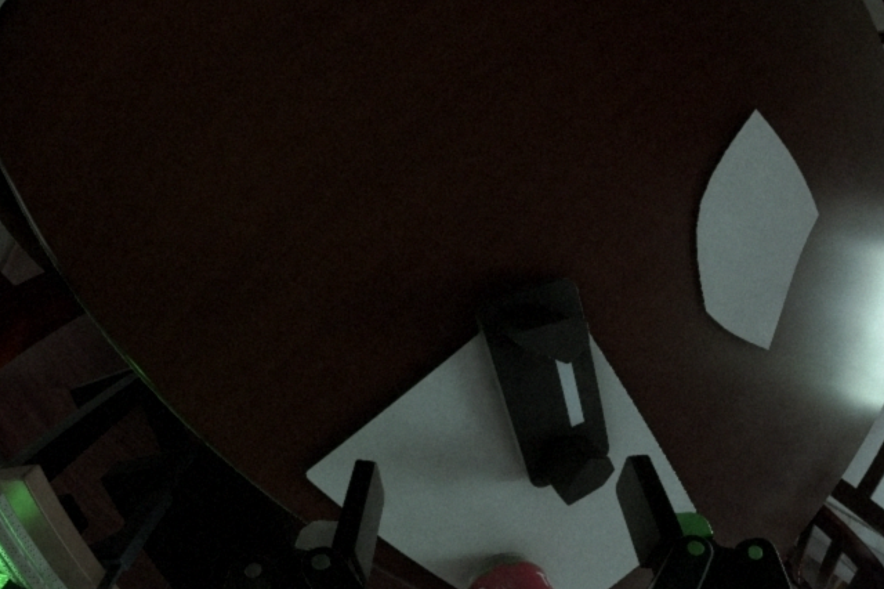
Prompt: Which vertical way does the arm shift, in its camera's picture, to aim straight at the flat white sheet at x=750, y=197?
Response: Up.

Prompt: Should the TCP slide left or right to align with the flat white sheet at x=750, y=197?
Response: Right.

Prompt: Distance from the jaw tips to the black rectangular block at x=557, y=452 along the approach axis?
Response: 7.5 cm.

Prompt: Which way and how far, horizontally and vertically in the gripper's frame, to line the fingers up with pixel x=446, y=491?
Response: Left: 2.9 cm and down: 11.1 cm.

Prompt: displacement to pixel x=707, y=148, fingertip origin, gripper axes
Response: Right: 16.9 cm, up: 10.6 cm and forward: 18.3 cm.

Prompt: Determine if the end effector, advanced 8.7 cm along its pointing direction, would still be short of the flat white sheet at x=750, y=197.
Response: Yep.

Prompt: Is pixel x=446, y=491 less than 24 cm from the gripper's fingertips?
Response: Yep.

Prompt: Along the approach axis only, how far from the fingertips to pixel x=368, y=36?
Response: 13.8 cm.

